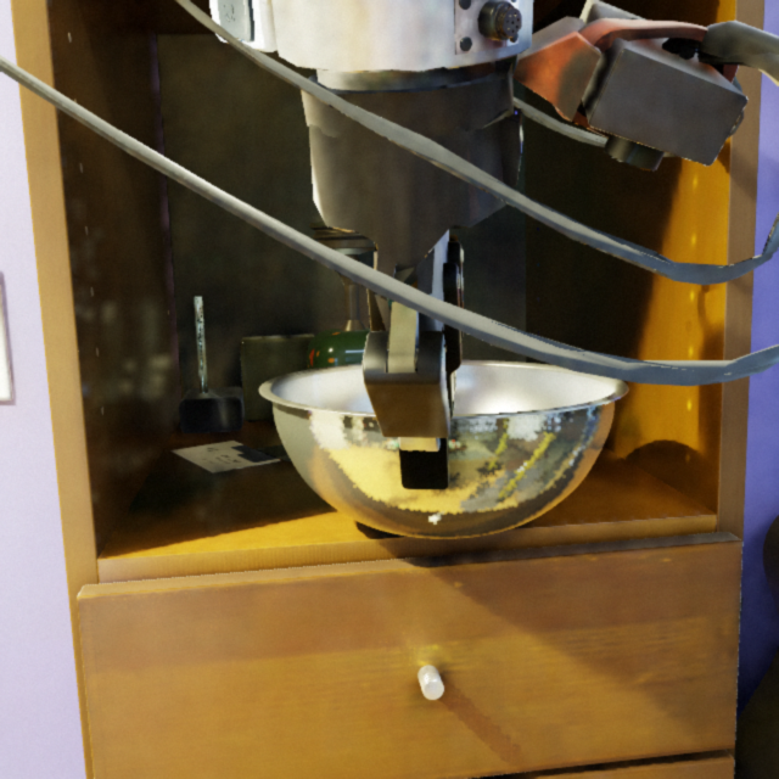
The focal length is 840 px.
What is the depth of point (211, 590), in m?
0.421
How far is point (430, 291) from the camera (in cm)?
29.3
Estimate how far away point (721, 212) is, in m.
0.448
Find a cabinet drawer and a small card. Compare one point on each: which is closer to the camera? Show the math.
Cabinet drawer: pixel (483, 662), depth ~ 44.6 cm
Small card: pixel (209, 457), depth ~ 63.0 cm
Depths: 44.6 < 63.0
Answer: cabinet drawer
